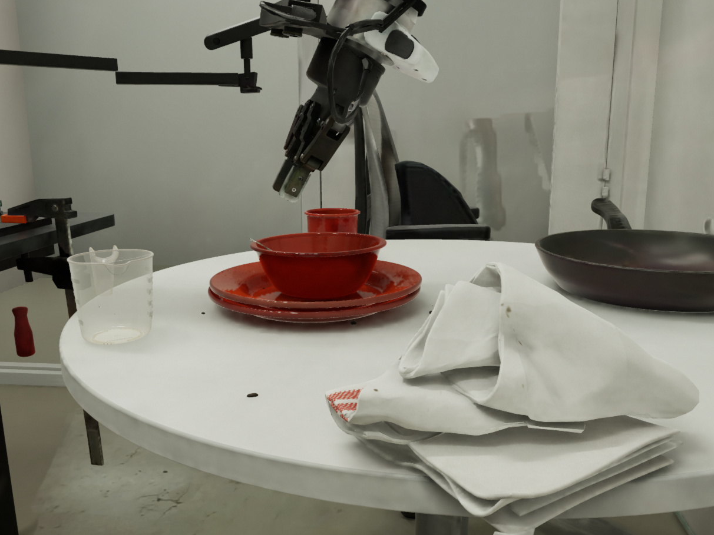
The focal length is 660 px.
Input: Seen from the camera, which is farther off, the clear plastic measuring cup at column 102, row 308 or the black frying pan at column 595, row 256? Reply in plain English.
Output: Out of the clear plastic measuring cup at column 102, row 308 and the black frying pan at column 595, row 256, the one further from the camera is the black frying pan.
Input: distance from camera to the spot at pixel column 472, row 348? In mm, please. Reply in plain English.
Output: From the lens, the spot at pixel column 472, row 348 is about 412 millimeters away.
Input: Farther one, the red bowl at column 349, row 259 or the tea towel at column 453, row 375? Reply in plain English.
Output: Ranking the red bowl at column 349, row 259 and the tea towel at column 453, row 375 by depth, the farther comes out as the red bowl.
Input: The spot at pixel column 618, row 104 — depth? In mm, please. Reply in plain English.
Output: From where the picture was taken, the spot at pixel column 618, row 104 is about 2072 millimeters away.
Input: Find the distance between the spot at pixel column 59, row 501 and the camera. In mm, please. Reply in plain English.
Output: Looking through the camera, the spot at pixel column 59, row 501 is about 1719 millimeters away.
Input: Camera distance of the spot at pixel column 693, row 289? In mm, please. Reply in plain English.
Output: The depth at the spot at pixel column 693, row 289 is 728 millimeters.
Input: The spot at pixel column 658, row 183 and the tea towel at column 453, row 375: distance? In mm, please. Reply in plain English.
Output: Going straight from the spot at pixel column 658, row 183 to the tea towel at column 453, row 375 covers 1852 millimeters.
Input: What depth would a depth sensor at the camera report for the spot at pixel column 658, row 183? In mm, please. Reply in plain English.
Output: In camera coordinates, the spot at pixel column 658, row 183 has a depth of 2023 millimeters.
